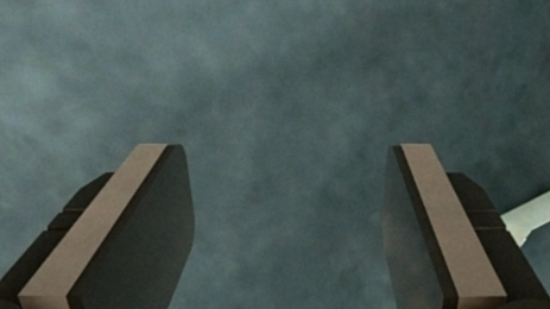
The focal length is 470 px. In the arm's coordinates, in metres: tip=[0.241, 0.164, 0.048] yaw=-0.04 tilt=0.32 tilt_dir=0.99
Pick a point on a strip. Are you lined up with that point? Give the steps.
Strip: at (548, 203)
Spot straight below the gripper: (260, 122)
Error right in the picture ≈ 0.113 m
Error up in the picture ≈ -0.034 m
Picture right, in the arm's axes = (cos(yaw), sin(yaw)) = (cos(-0.04), sin(-0.04)) = (0.999, -0.040)
Picture up, in the arm's axes = (-sin(yaw), cos(yaw)) = (0.040, 0.999)
Move = error right · picture right + error up · picture up = 0.113 · (0.999, -0.040) + (-0.034) · (0.040, 0.999) = (0.112, -0.038) m
Target = tip + move = (0.241, 0.164) + (0.112, -0.038) = (0.353, 0.126) m
Length of the move = √(0.112² + (-0.038)²) = 0.118 m
Lined up (within 0.02 m)? 0.118 ≥ 0.02, so no
